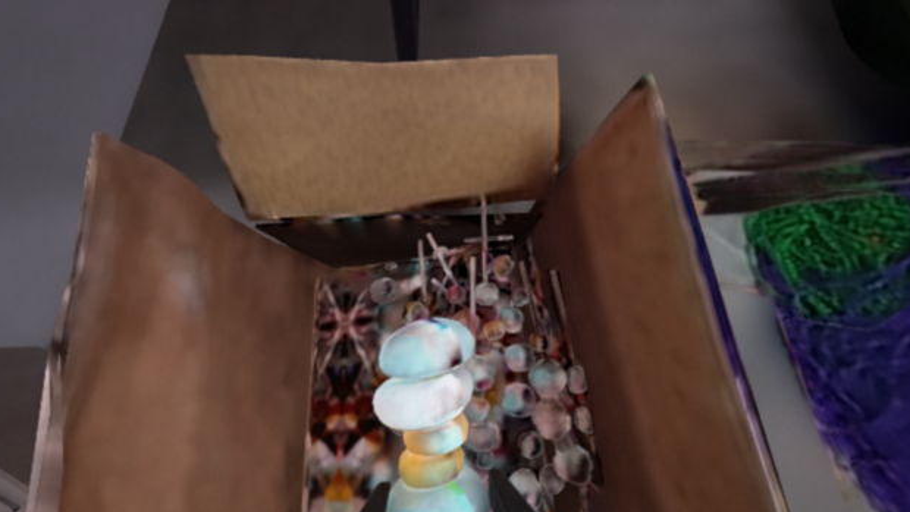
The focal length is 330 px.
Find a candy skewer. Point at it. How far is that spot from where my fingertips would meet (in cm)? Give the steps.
Where the fingertips would meet: at (439, 495), depth ≈ 8.8 cm
Candy skewer: at (427, 396), depth ≈ 7.7 cm
Ahead = object depth - fingertip depth = 7.7 - 8.8 = -1.1 cm
Right of the fingertips ≈ -0.3 cm
Down from the fingertips ≈ -3.2 cm
Distance = √(ahead² + right² + down²) = √((-1.1)² + (-0.3)² + (-3.2)²) = 3.4 cm
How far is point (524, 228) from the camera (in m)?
0.368
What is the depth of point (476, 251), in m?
0.377
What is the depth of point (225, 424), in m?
0.250
